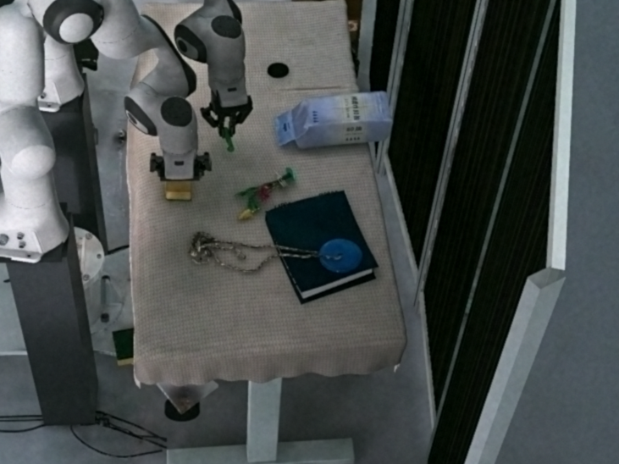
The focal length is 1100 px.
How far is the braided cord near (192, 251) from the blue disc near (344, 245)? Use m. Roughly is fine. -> Approx. 0.4m.
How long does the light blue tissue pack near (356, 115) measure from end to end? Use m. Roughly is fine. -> Approx. 0.3m.
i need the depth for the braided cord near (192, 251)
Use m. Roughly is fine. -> Approx. 2.6m.
